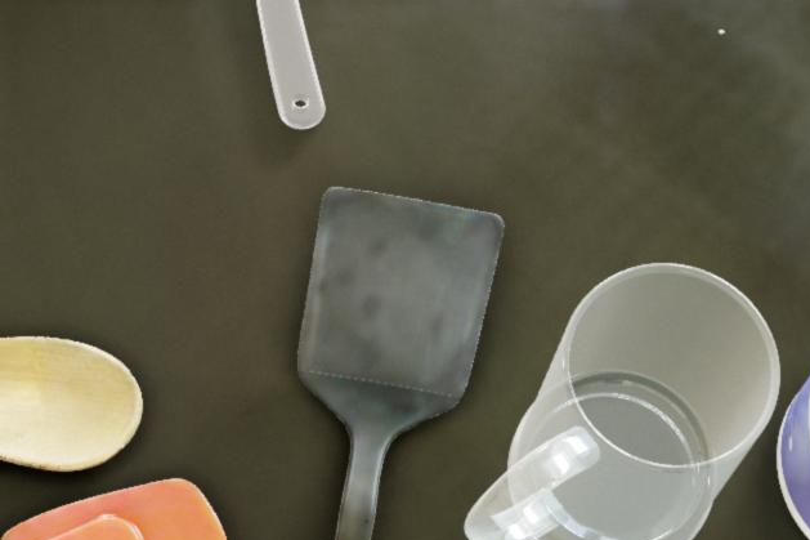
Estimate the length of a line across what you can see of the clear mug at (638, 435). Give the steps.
Real span ≈ 8.5 cm
Endpoints: (542, 385), (726, 481)
Span in pixels = √((726 − 542)² + (481 − 385)²) = 208 px
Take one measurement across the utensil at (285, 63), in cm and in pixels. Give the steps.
Real span ≈ 2.2 cm
Endpoints: (267, 68), (312, 56)
Span in pixels = √((312 − 267)² + (68 − 56)²) = 47 px
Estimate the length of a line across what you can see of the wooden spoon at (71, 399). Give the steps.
Real span ≈ 6.0 cm
Endpoints: (71, 340), (71, 470)
Span in pixels = 470 − 340 = 130 px
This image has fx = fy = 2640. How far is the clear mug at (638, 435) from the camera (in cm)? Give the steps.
Distance = focal length × real span / span in pixels = 2640 × 8.5 / 208 = 107.9 cm
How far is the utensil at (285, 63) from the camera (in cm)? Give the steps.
Distance = focal length × real span / span in pixels = 2640 × 2.2 / 47 = 123.6 cm
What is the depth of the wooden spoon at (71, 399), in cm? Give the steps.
Distance = focal length × real span / span in pixels = 2640 × 6.0 / 130 = 121.8 cm
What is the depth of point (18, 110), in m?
1.219
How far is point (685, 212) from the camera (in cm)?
124.4
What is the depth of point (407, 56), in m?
1.253
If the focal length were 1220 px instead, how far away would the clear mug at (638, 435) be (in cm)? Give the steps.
Distance = focal length × real span / span in pixels = 1220 × 8.5 / 208 = 49.9 cm
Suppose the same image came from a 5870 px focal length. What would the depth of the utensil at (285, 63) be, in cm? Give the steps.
Distance = focal length × real span / span in pixels = 5870 × 2.2 / 47 = 274.8 cm
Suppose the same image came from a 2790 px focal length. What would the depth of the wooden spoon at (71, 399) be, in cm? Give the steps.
Distance = focal length × real span / span in pixels = 2790 × 6.0 / 130 = 128.8 cm
